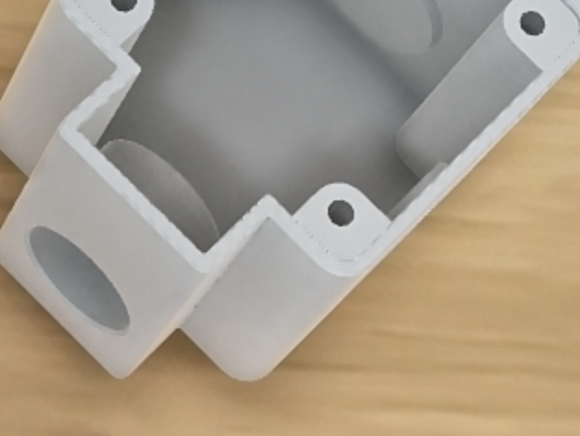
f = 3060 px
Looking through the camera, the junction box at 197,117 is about 18 inches away.
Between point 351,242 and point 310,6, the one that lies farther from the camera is point 310,6.
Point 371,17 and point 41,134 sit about 2 inches from each other.
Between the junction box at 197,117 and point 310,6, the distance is 1 inch.
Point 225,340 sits 17 inches from the camera.
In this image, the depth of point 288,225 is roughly 16 inches.
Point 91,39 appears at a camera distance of 16 inches.
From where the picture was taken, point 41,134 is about 17 inches away.
